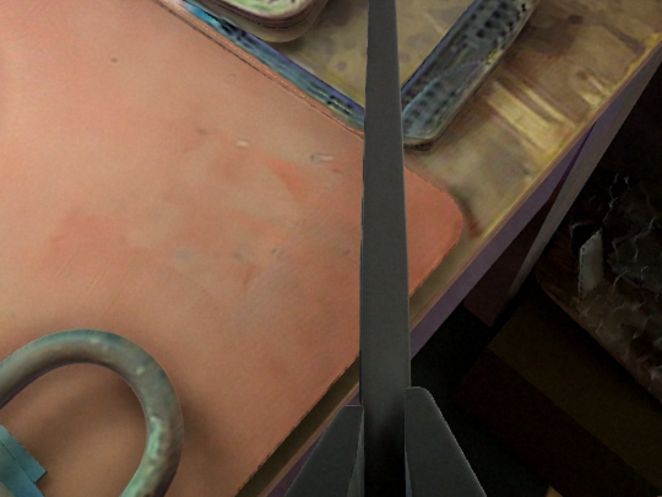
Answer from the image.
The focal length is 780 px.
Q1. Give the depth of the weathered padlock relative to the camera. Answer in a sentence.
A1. Seen from the camera, the weathered padlock lies at a depth of 14.1 centimetres.

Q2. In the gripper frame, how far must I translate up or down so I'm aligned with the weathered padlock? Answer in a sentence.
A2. In the end effector frame, the vertical misalignment between the approach axis and the weathered padlock is 2.9 centimetres down.

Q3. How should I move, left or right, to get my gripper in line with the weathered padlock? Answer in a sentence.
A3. In this image, the weathered padlock sits on the gripper's left.

